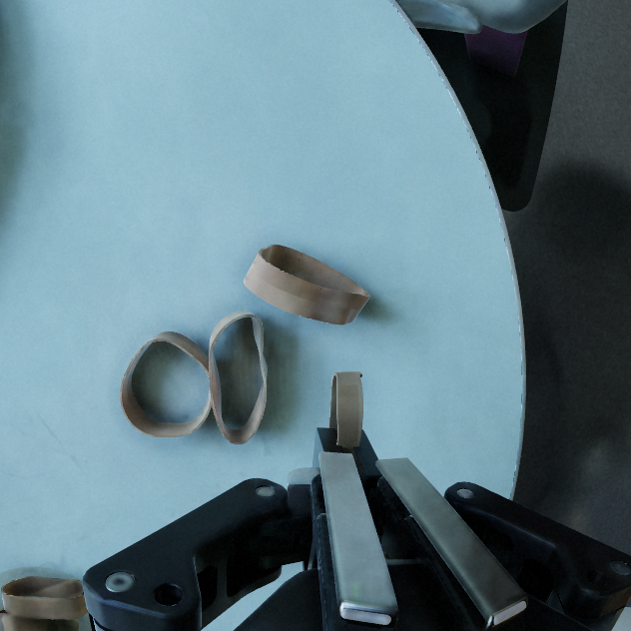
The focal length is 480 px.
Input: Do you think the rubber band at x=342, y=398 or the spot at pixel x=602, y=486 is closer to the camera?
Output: rubber band at x=342, y=398
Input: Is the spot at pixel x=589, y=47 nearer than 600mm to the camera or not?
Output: No.
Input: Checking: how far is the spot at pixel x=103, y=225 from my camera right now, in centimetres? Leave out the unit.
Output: 18.3
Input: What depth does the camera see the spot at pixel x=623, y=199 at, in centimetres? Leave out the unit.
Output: 134.9
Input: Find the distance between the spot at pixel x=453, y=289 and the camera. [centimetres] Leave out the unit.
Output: 20.4
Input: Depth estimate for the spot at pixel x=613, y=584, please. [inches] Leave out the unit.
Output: 3.2
